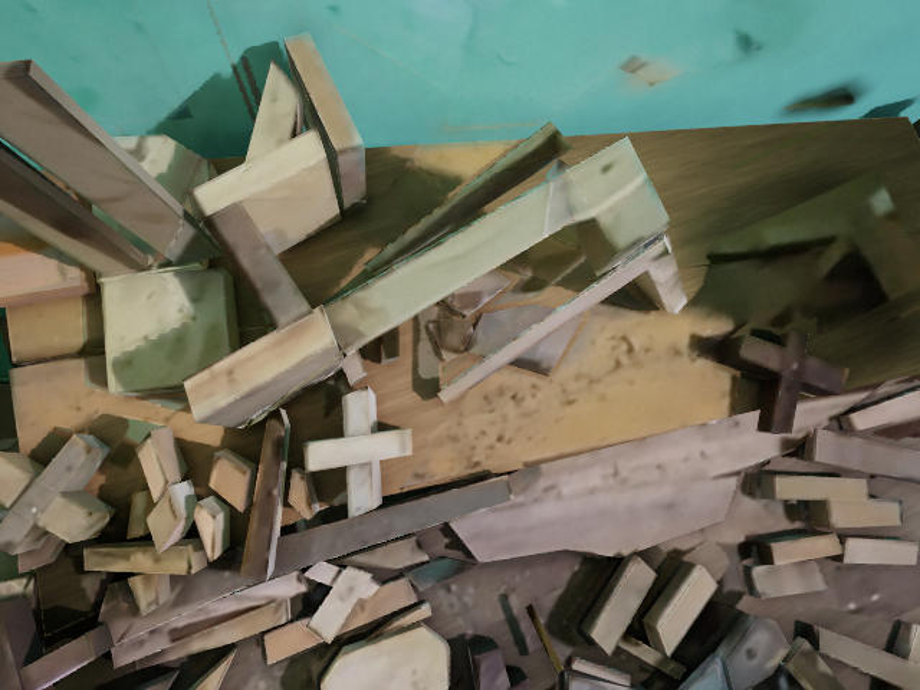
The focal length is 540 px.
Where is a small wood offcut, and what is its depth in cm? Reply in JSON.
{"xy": [306, 496], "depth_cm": 37.9}
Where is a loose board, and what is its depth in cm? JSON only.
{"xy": [398, 518], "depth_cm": 39.9}
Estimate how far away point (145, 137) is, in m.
0.410
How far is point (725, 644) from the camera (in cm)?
44.1
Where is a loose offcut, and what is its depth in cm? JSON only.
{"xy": [857, 490], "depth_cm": 48.8}
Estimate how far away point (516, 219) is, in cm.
33.3
